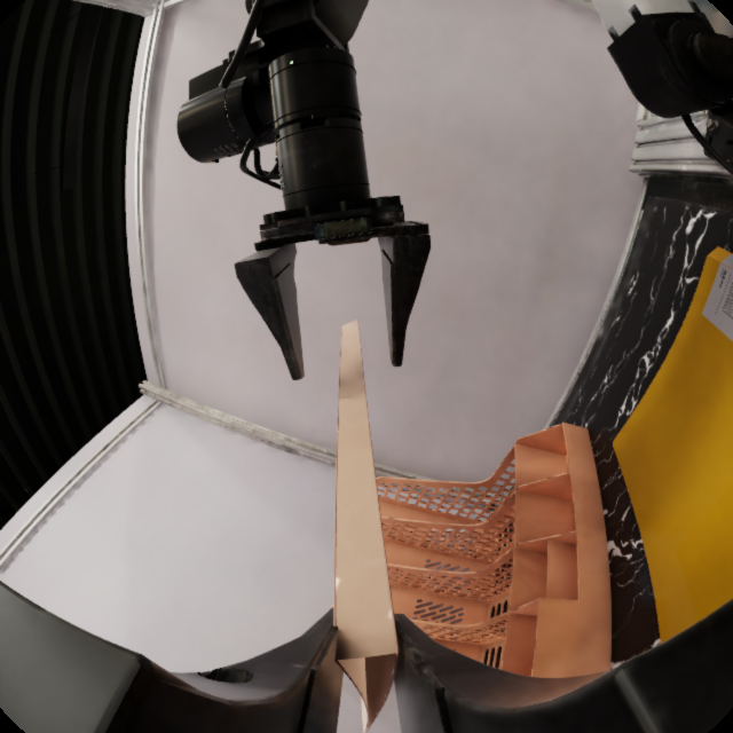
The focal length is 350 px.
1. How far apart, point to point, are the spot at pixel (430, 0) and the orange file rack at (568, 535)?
0.773 m
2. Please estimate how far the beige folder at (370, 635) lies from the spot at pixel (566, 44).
0.694 m
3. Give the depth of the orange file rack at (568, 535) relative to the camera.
0.295 m
